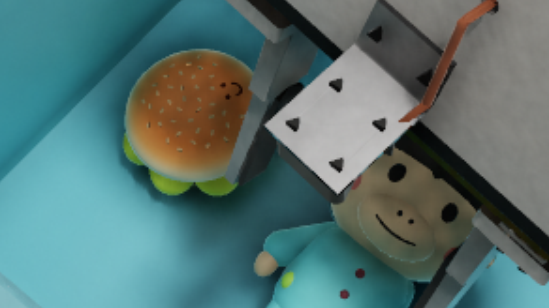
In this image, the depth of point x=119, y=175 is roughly 587 millimeters.
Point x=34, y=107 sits 579 millimeters from the camera.
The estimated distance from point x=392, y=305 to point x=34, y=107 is 158 millimeters.
